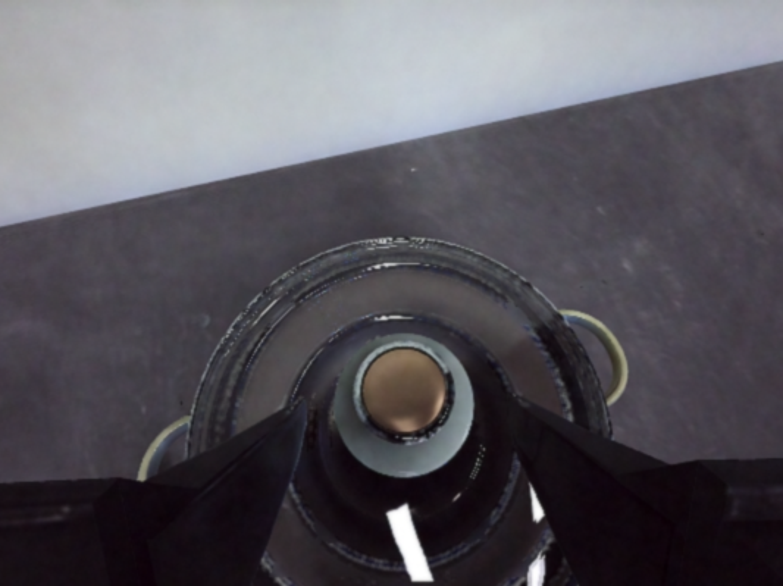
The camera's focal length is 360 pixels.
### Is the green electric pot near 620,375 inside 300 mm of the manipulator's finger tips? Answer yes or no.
Yes

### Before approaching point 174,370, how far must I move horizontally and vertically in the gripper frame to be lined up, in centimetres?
Go 22.5 cm to the left and 8.0 cm down.

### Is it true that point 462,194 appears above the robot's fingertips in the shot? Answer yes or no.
Yes.

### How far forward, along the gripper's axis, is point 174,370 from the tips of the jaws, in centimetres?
21.4 cm ahead.

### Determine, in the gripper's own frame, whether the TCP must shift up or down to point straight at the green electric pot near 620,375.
Shift down.

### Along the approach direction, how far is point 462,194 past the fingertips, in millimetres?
Around 353 mm forward.

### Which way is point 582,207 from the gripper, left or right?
right

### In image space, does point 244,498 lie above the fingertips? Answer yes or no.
No.

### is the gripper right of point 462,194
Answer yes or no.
No

